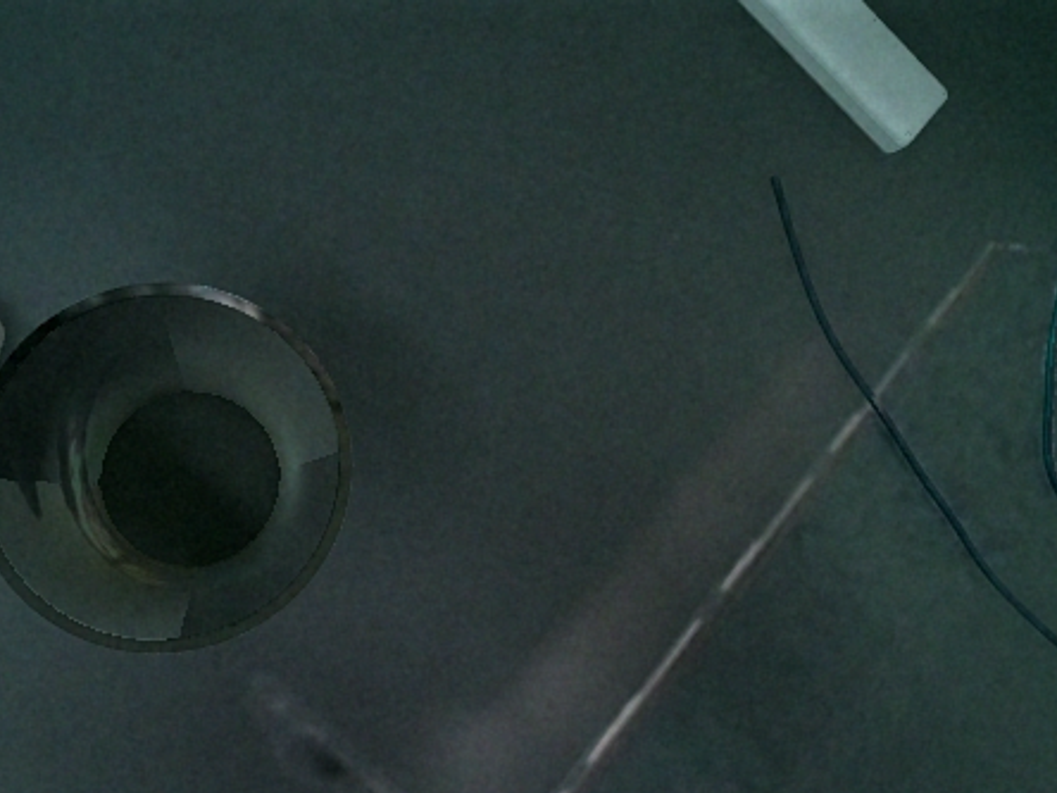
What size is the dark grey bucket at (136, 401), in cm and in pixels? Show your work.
Physical span ≈ 17.7 cm
Opposite edges: (26, 602), (295, 333)
Apparent span = √((295 − 26)² + (602 − 333)²) = 380 px
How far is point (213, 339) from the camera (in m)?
0.502
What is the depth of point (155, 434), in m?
0.634
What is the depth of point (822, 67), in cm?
74.3
